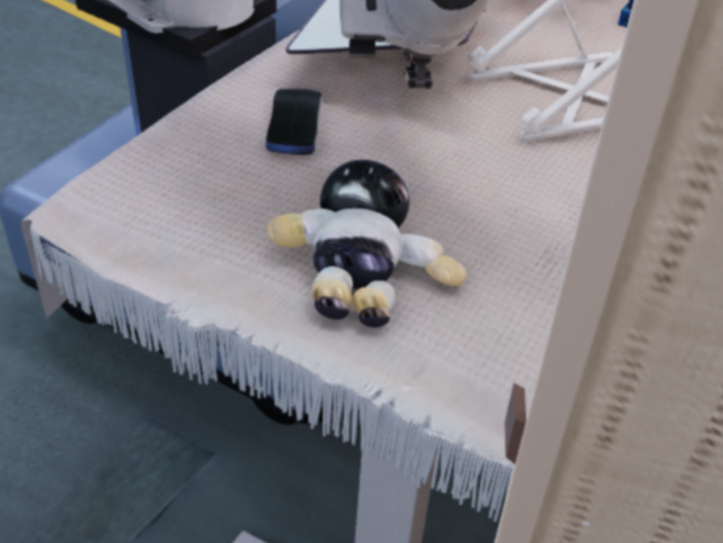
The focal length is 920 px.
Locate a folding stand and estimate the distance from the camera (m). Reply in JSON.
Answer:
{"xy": [534, 126], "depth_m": 1.075}

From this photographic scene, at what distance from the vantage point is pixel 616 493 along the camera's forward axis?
0.650m

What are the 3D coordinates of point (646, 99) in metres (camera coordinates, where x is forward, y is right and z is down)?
(0.439, 0.136, -0.082)

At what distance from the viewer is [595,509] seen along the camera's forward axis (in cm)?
66.8

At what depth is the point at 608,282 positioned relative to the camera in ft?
1.689

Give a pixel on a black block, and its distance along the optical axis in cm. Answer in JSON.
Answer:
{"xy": [291, 125], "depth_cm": 105.4}

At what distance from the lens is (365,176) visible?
89.7 centimetres

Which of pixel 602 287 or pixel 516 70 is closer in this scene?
pixel 602 287

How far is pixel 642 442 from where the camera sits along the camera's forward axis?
0.609 meters

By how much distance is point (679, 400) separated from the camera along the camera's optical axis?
0.575 metres

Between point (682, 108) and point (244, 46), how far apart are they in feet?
2.924

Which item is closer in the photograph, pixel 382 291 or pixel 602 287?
pixel 602 287

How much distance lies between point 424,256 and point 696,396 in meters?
0.358

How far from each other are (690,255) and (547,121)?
0.599 meters

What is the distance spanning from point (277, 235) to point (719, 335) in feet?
1.533

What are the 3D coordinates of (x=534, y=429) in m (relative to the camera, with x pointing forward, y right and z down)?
(0.610, 0.117, 0.107)

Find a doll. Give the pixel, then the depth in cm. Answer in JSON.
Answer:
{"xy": [341, 262], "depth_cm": 85.2}

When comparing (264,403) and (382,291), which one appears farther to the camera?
(264,403)

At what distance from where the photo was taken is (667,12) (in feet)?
1.348

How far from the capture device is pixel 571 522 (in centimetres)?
68.6
